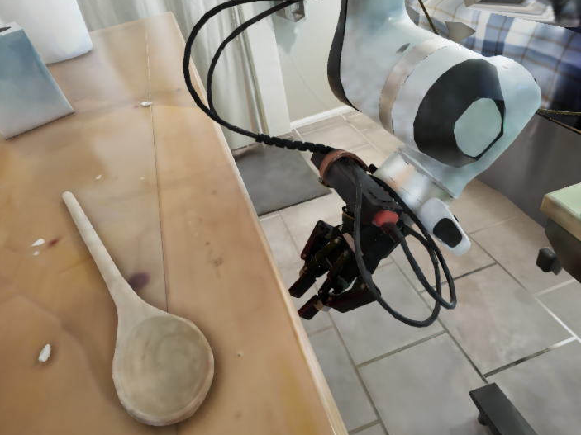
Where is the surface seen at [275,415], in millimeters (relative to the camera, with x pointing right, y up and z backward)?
(-8, -107, -199)

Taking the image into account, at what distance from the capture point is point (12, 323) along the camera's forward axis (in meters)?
0.278

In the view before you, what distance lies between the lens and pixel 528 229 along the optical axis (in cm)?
140.3

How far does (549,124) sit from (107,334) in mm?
1438

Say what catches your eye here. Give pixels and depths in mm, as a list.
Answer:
- blue-grey box (11,63): 520 mm
- wooden spoon (173,347): 232 mm

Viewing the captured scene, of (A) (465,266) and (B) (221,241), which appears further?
(A) (465,266)

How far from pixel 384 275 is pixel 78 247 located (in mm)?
1151

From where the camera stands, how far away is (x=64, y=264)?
1.047 ft

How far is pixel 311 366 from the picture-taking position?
0.712 feet

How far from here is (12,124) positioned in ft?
1.816

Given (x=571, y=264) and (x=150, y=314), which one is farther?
(x=571, y=264)

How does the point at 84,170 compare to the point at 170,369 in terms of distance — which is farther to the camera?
the point at 84,170

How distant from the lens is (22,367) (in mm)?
247

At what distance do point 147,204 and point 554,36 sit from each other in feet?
4.259

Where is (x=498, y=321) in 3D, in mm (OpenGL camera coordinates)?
(639, -320, -1147)

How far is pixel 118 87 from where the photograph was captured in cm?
65.5

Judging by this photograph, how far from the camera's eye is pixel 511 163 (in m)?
1.449

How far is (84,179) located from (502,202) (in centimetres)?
156.2
